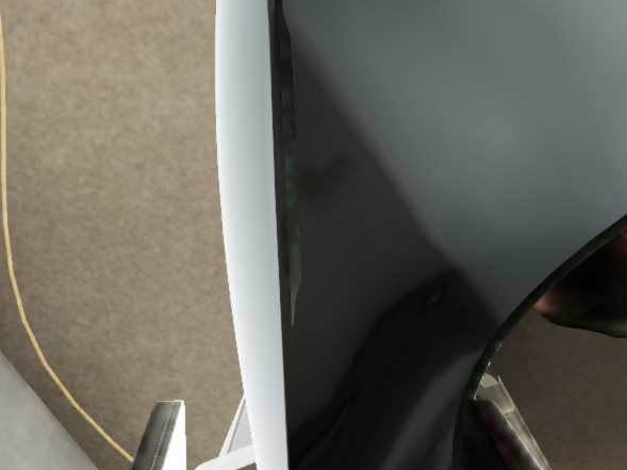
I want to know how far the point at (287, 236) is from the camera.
Approx. 4.8 in.
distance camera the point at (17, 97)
Approx. 27.4 in.
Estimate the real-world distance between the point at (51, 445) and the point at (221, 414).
Approx. 9.1 in.
